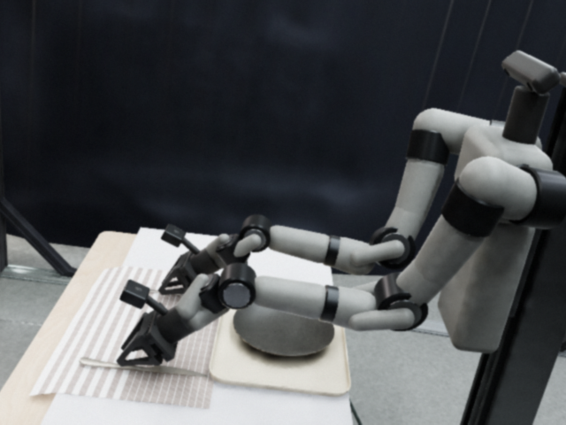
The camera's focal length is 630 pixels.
pixel (302, 42) behind the silver table knife at (92, 362) (depth) = 1.28 m
farther from camera (pixel (426, 139) vs pixel (253, 166)) = pixel (253, 166)
distance camera to pixel (141, 65) = 2.50 m
more distant: pixel (38, 320) or pixel (257, 396) = pixel (38, 320)
depth of pixel (320, 231) = 2.79 m
pixel (426, 139)–the silver table knife at (92, 362) distance = 0.77 m
